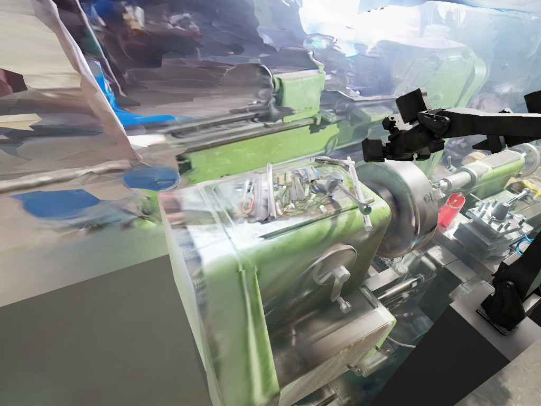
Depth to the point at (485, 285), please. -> 73.1 cm
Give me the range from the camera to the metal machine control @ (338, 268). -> 90.5 cm
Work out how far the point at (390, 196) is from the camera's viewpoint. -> 107.3 cm
